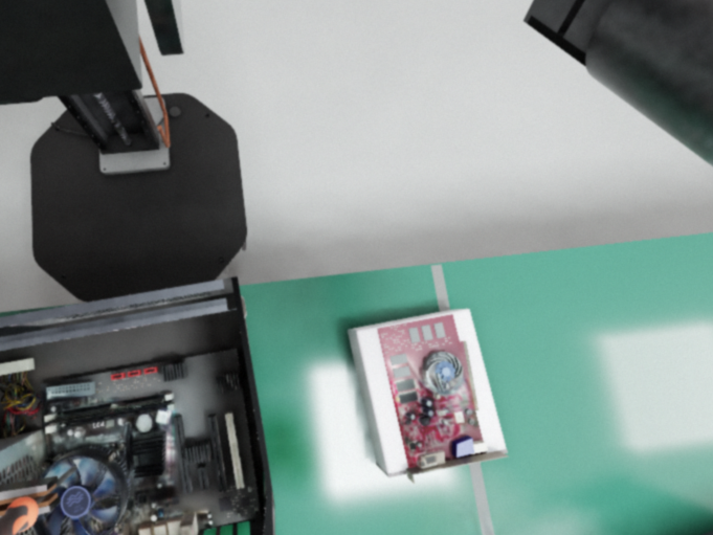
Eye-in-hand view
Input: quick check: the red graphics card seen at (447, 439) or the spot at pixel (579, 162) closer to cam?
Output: red graphics card seen at (447, 439)
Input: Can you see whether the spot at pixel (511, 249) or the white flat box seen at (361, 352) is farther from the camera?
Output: spot at pixel (511, 249)
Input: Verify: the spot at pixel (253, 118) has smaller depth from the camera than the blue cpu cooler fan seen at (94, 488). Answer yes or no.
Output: No
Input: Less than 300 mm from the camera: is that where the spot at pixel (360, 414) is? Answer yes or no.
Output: No
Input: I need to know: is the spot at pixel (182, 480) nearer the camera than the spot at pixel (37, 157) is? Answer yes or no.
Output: Yes
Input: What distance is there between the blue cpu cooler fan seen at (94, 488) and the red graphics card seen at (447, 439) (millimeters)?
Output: 403
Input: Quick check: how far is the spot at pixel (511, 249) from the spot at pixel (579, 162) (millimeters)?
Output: 409
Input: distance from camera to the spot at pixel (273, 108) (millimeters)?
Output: 1347
